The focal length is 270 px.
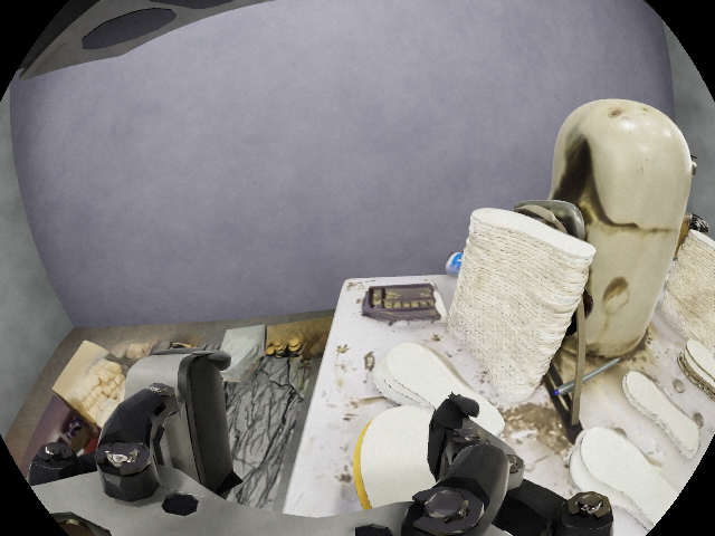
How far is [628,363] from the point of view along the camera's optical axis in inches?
9.41

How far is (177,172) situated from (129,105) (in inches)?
22.88

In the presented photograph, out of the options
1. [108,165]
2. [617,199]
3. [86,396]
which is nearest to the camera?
[617,199]

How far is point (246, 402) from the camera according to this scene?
1.119m

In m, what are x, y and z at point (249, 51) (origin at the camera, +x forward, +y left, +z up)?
(0.973, 0.536, 1.075)

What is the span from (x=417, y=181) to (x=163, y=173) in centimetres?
142.8

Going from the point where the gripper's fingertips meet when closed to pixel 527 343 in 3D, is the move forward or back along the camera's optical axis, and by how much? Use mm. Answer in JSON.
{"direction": "forward", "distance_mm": 144}

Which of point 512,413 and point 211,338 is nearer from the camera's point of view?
point 512,413

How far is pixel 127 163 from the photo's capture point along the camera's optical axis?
1135 millimetres

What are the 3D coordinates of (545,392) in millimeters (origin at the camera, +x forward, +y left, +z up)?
(254, -232, -154)

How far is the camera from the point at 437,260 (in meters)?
1.584

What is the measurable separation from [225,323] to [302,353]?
71.1cm

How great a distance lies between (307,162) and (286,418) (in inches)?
47.96

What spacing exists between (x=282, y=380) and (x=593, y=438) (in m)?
1.284

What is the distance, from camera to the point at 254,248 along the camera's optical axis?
146.4 centimetres

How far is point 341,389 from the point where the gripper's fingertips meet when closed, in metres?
0.235

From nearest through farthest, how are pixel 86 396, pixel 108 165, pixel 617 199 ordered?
pixel 617 199 → pixel 86 396 → pixel 108 165

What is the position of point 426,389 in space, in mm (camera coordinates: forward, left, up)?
(273, -76, -134)

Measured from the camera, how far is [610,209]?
0.215m

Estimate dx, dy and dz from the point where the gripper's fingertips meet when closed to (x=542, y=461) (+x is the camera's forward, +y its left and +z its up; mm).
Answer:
(81, -199, -136)

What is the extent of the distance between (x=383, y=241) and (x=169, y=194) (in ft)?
4.214

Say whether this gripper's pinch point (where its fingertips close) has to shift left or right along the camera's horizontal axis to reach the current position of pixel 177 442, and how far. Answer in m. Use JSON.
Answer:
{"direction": "left", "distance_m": 0.033}

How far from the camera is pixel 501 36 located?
96.8 cm

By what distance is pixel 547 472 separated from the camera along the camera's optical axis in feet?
0.549

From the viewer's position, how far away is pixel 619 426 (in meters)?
0.172

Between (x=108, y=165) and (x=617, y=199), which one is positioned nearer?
(x=617, y=199)

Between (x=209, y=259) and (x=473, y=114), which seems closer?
(x=473, y=114)
